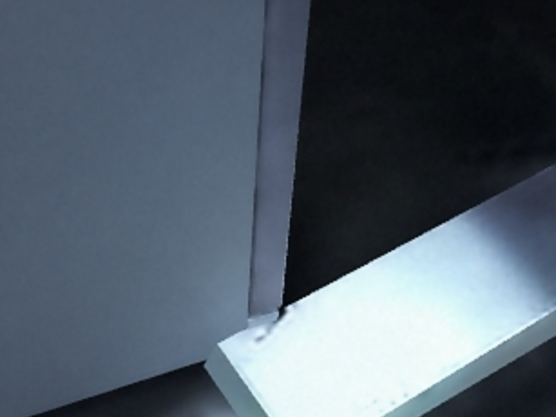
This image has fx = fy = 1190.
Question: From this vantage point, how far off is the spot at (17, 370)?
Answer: 58.1 cm.

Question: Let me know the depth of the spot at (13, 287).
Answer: 52.9 cm.

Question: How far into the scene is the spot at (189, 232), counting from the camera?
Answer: 54.8 cm.

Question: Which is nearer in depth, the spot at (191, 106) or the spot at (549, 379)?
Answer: The spot at (191, 106).

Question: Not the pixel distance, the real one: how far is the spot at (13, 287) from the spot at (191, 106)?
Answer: 11.9 cm.

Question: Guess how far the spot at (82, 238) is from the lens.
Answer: 52.1 cm.

